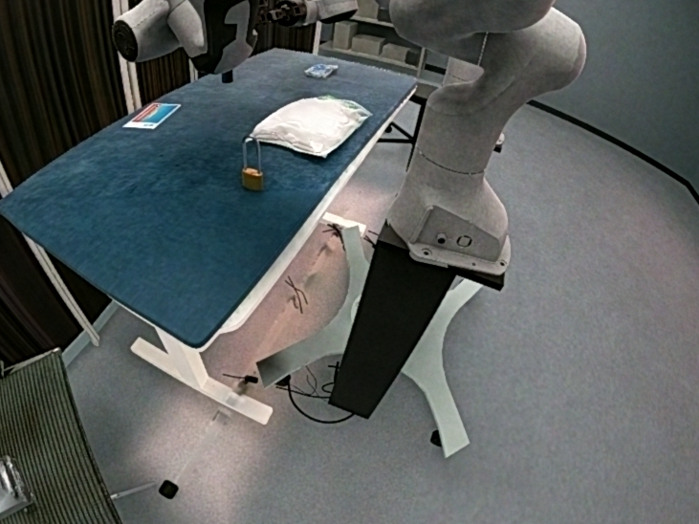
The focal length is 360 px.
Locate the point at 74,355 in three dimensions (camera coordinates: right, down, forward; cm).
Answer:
(-92.7, 33.2, 94.8)

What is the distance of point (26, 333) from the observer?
735mm

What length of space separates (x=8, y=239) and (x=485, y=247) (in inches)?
41.26

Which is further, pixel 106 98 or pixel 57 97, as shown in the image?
pixel 106 98

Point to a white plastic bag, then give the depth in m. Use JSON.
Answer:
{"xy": [355, 118], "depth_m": 0.807}

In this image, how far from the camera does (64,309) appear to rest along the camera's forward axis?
865 mm

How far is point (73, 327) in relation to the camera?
0.92 meters

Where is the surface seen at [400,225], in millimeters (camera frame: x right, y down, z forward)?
(79, -57, 558)

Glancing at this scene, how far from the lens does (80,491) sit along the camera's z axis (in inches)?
16.49

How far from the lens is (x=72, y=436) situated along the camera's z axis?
48.1 centimetres

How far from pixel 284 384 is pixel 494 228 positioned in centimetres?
83.2

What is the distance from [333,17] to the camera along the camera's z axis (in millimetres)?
797

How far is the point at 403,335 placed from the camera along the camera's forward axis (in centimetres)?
71.4

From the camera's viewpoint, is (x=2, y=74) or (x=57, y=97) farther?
(x=57, y=97)

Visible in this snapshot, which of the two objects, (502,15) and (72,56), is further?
(72,56)

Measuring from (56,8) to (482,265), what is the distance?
1.09 meters

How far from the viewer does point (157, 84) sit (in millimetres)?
1041

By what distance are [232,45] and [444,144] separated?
29.5 centimetres
